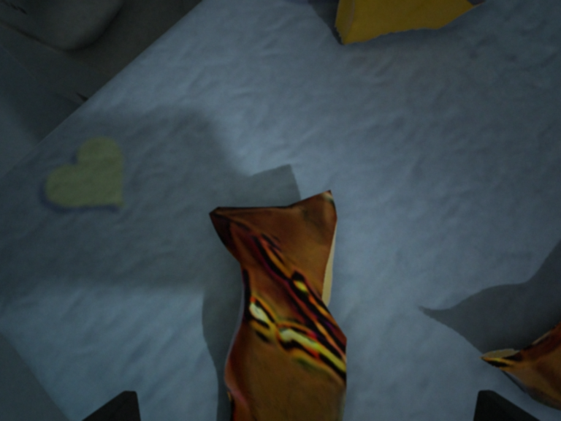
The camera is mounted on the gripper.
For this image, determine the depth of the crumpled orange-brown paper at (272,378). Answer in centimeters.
Approximately 17.6 cm
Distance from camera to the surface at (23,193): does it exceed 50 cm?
No
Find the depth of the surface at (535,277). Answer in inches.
Approximately 8.3 in
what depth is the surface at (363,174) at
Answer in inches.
Approximately 8.9 in
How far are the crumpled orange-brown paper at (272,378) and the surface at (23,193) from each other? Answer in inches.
Approximately 6.1 in
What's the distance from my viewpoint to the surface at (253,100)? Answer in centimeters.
Approximately 23.9 cm
